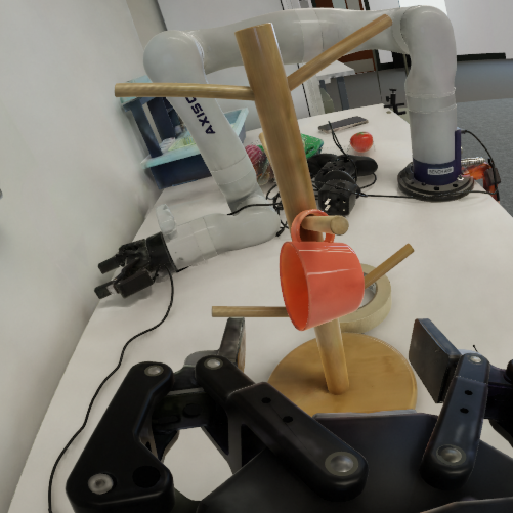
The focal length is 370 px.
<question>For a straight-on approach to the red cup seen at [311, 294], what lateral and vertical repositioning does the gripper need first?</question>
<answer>left 0.1 inches; up 0.0 inches</answer>
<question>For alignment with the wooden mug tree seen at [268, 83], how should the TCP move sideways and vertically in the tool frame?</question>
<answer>left 1.1 inches; up 4.8 inches</answer>
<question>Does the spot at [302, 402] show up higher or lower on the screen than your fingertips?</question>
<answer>lower</answer>
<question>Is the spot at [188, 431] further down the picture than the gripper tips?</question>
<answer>yep</answer>
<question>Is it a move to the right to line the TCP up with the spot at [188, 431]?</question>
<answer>nope</answer>
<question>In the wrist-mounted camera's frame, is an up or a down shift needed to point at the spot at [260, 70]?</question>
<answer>up</answer>
